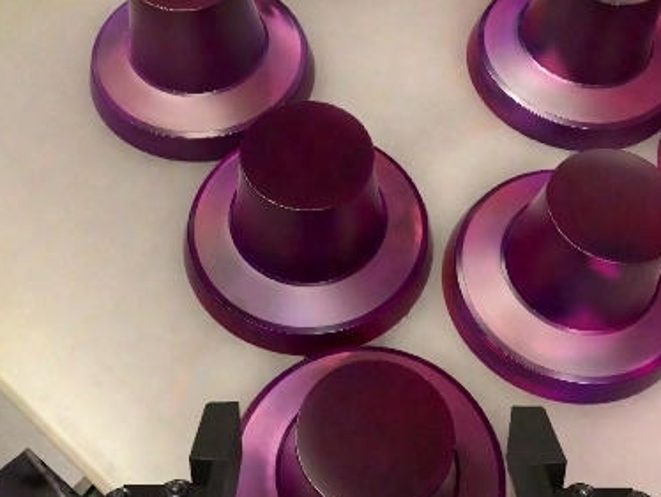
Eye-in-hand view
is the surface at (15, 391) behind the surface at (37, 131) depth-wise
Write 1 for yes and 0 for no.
0
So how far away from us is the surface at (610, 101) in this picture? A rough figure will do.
approx. 0.27 meters
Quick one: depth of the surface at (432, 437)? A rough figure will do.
approx. 0.18 meters
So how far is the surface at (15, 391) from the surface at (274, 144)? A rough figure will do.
approx. 0.10 meters
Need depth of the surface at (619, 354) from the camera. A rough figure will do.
approx. 0.23 meters
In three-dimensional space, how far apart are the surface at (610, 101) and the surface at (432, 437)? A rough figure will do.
approx. 0.15 meters
